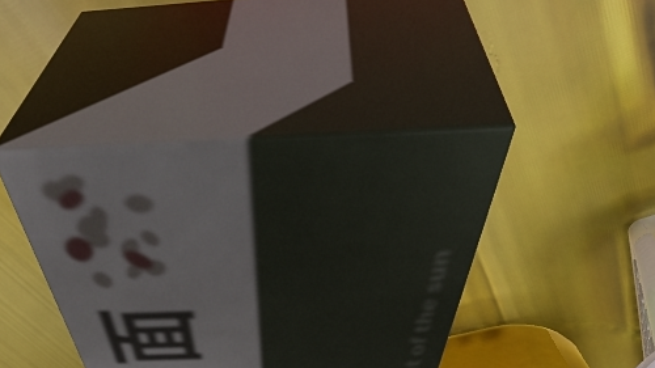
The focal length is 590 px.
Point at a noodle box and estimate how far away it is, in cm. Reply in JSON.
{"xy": [275, 177], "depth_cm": 7.1}
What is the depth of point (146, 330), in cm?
9.4
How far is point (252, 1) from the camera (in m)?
0.094
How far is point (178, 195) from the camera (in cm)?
7.4
